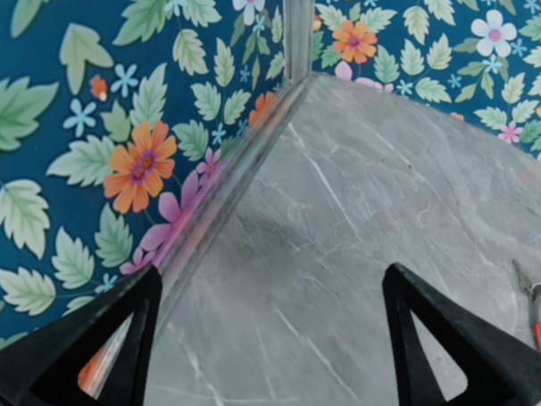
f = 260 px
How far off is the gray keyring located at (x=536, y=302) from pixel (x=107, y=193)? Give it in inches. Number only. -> 20.1
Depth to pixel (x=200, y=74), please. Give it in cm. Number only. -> 26.8
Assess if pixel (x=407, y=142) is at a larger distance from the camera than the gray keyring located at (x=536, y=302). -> Yes
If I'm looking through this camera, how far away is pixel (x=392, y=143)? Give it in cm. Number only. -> 33.8
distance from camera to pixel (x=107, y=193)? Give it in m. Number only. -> 0.210
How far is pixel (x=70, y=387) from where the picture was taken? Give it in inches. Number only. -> 1.4
